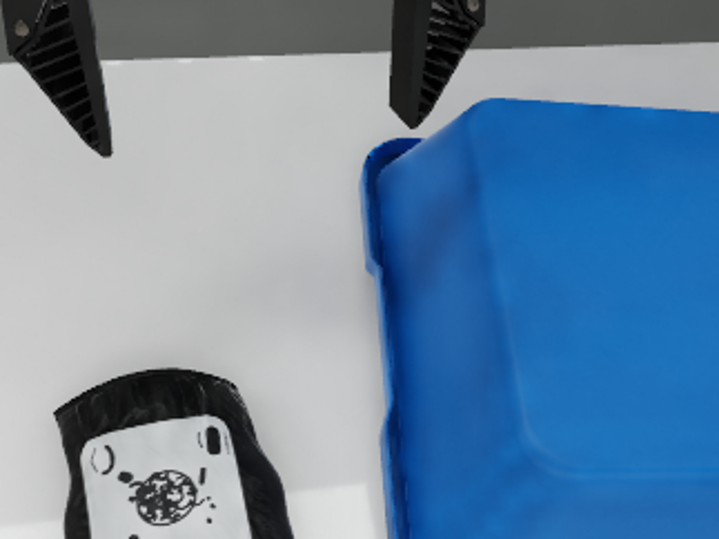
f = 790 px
### What's the distance from my viewpoint to the spot at pixel (141, 439) (inches)? Round it. Leave out the unit.
11

### Let me know the depth of the spot at pixel (684, 250). Report lengths in inches. Round it. Leave out the unit.
13

### What's the distance from my viewpoint to the spot at pixel (230, 520) (inches)? Round it. Leave out the unit.
11

### Less than 30in from the camera: is that where the spot at pixel (348, 7) is? (yes/no)
No

### Of the spot at pixel (648, 324) and the spot at pixel (375, 50), which sits deeper in the scene?
spot at pixel (375, 50)

### Tell me how far into the scene the spot at pixel (704, 319) sits, measured from the camera. Report lengths in inches. Round it. Leave out the unit.
12

### Straight-line distance, the spot at pixel (348, 7) to the spot at pixel (230, 520) (inches)? Round it. Leave out the unit.
58

### Between the spot at pixel (648, 324) and the spot at pixel (141, 439), how far is it (inches)? Round it. Leave out the unit.
8

